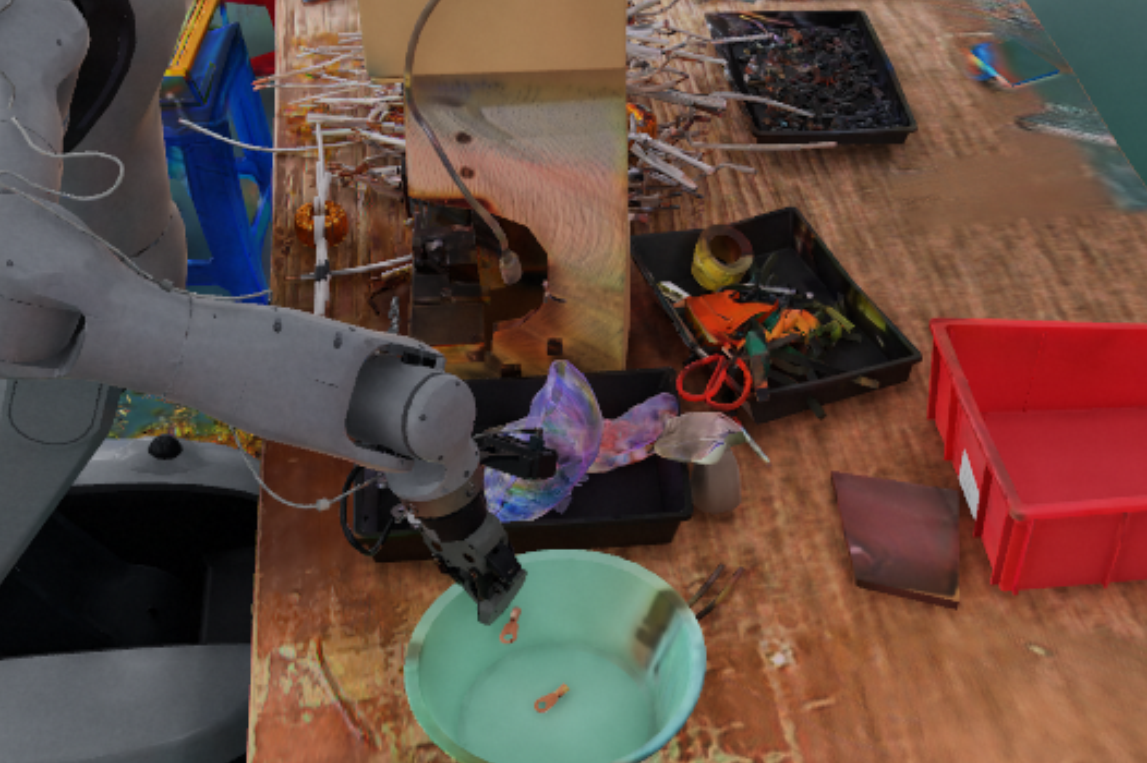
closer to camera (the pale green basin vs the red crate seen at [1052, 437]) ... The pale green basin
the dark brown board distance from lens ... 1.6 m
